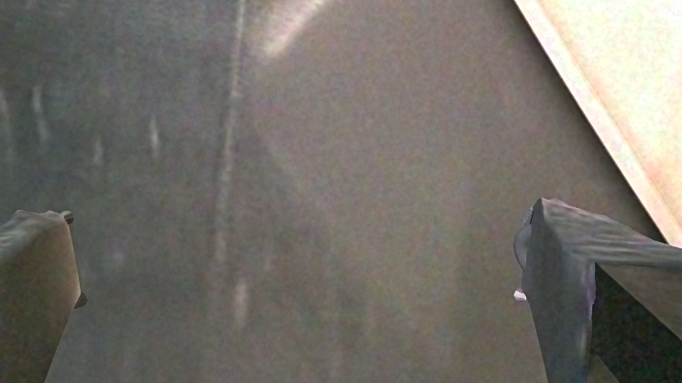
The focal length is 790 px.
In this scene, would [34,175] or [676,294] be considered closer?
[676,294]

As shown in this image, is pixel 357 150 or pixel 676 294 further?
pixel 357 150

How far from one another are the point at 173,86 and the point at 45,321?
0.28 metres

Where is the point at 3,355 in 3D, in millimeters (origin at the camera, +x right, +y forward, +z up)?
(-38, 91, -18)

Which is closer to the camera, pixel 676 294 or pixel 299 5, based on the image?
pixel 676 294

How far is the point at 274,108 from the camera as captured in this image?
1.226ft

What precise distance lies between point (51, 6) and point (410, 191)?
19.0 cm

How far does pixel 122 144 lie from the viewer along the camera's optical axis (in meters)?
0.38

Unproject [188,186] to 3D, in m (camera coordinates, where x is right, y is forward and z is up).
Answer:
(-0.071, 0.374, 0.002)

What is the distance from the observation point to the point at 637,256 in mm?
83

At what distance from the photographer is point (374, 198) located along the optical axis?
371 mm

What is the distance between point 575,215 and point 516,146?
0.28m

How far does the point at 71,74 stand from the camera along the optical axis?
0.38 meters

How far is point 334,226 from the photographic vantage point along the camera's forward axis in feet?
1.22

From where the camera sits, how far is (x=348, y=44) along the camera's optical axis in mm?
374

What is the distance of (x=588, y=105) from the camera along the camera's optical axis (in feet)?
1.18

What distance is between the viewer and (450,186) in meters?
0.37

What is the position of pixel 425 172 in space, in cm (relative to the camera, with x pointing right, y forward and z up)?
(4.0, 37.1, 0.9)

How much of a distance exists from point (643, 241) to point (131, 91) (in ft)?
1.05

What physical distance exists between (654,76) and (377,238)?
0.15 meters
